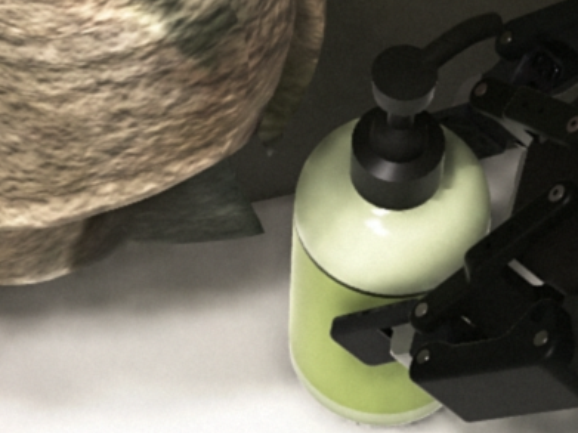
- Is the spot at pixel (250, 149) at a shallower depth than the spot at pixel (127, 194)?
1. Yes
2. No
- 2
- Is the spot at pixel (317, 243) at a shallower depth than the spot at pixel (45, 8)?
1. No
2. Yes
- 1
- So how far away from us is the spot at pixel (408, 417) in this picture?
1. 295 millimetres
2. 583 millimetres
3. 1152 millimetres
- 3
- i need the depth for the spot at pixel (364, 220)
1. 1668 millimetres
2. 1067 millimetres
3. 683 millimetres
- 2
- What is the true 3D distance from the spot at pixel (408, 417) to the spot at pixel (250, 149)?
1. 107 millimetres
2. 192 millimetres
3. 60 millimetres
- 1
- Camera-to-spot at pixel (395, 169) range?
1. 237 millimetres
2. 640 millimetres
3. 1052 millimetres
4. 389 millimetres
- 3
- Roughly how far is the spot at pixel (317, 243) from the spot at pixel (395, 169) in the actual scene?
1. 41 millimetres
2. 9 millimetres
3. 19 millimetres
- 1
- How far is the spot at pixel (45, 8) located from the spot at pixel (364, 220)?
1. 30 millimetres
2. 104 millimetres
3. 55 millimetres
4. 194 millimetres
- 4
